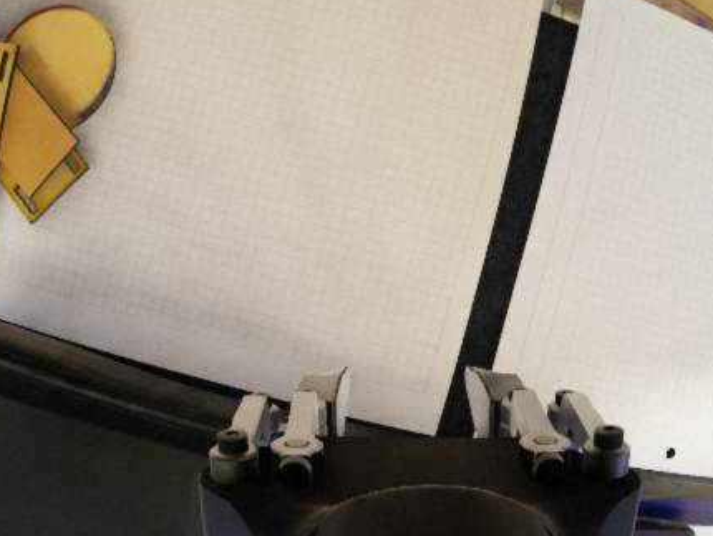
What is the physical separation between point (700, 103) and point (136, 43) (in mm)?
256

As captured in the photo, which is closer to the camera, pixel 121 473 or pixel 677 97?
pixel 121 473

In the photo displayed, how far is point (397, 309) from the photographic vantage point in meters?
0.260

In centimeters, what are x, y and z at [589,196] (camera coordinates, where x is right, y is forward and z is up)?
(10.1, 26.2, 3.1)

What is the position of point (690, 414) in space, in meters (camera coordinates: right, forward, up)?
(0.160, 0.273, -0.072)

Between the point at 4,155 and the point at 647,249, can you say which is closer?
the point at 4,155

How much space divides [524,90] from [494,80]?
0.045 feet

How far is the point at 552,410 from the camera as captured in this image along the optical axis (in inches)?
6.47

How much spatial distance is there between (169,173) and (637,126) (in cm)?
20.4

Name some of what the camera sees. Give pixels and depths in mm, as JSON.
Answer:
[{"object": "white sheet", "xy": [659, 269], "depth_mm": 267}, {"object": "round wooden disc", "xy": [55, 60], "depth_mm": 236}]

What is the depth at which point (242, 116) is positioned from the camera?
0.250 m

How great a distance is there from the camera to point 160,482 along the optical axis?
8.93 inches

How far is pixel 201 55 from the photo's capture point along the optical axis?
247mm

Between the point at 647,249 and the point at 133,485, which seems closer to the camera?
the point at 133,485

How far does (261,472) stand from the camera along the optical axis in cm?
12.8

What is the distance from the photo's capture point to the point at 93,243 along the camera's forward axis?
0.820 ft

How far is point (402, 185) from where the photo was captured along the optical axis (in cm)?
25.7

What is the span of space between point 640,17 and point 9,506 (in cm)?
34.8
